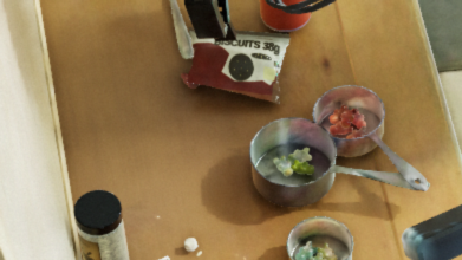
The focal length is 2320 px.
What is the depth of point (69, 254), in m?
2.13
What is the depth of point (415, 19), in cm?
242.5
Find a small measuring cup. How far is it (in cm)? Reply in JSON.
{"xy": [320, 225], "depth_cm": 225.3}
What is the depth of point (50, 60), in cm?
238.4
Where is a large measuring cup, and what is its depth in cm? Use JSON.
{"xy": [306, 190], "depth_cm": 226.3}
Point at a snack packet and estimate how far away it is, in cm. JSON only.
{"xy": [247, 64], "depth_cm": 234.8}
